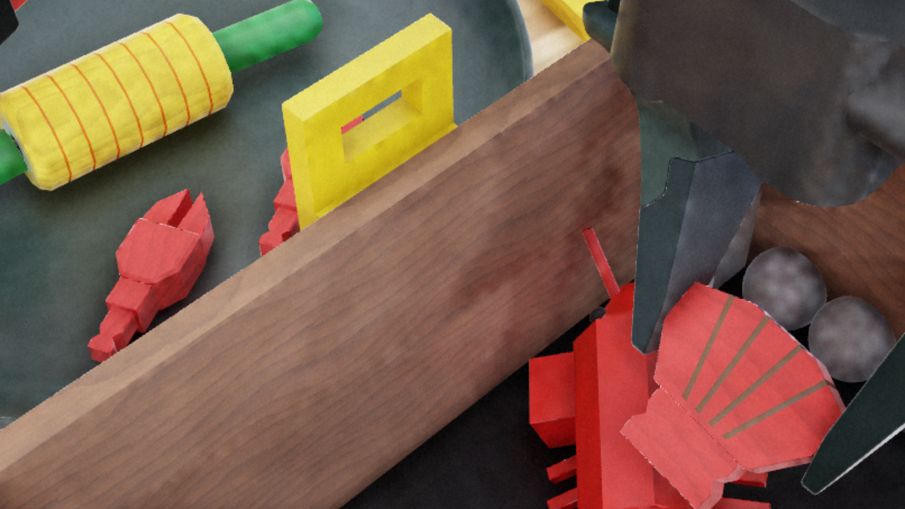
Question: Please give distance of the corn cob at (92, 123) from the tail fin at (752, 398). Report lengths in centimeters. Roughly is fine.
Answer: 22cm.

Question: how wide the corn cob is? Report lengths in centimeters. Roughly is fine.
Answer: 3cm.

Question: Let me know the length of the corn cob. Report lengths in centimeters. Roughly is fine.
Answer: 7cm.

